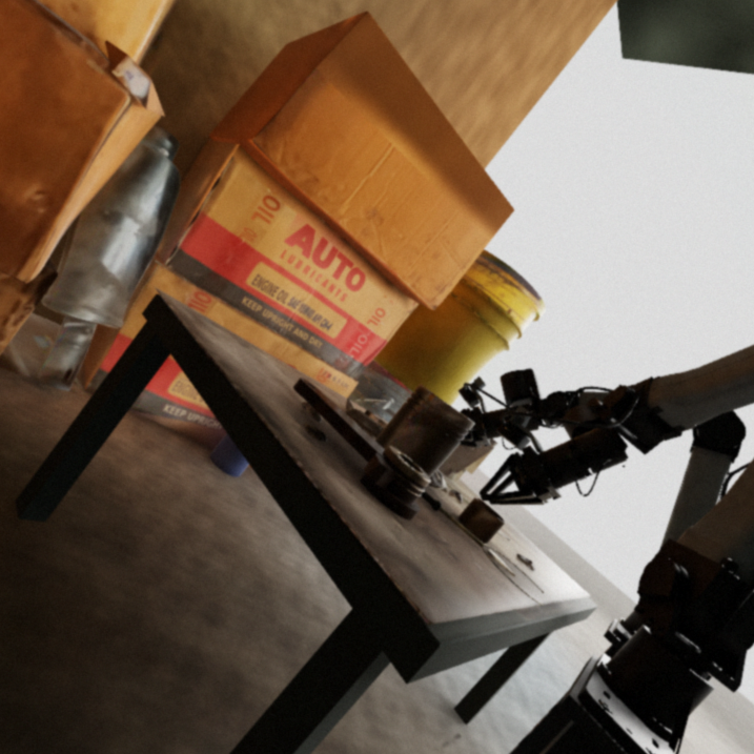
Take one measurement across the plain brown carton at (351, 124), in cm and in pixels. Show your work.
Actual size ≈ 73.4 cm
Endpoints: (272, 61), (492, 238)
Apparent size = √((492 - 272)² + (238 - 61)²) = 282 px
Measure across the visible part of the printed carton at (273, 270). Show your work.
Actual size ≈ 33.0 cm
Endpoints: (240, 311), (318, 215)
Apparent size = √((318 - 240)² + (311 - 215)²) = 124 px
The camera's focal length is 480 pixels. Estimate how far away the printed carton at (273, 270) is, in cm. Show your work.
Distance from the camera = focal length × actual size / apparent size = 480 × 33.0 / 124 = 127.7 cm
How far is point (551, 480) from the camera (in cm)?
69.8
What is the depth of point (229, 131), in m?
1.225
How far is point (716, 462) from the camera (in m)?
0.787
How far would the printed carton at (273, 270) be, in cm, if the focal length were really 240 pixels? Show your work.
Distance from the camera = focal length × actual size / apparent size = 240 × 33.0 / 124 = 63.9 cm
